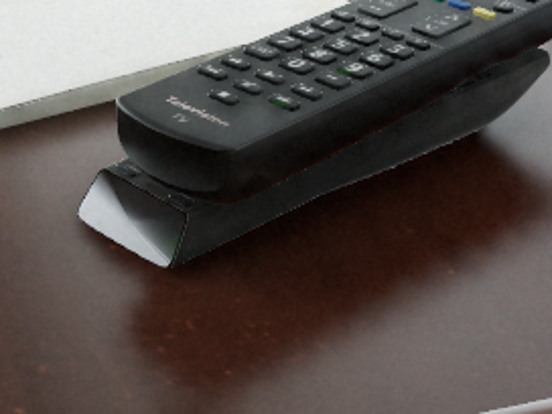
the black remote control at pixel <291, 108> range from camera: 0.42 metres
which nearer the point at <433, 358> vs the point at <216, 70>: the point at <433, 358>
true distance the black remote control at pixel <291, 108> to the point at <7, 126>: 0.13 metres
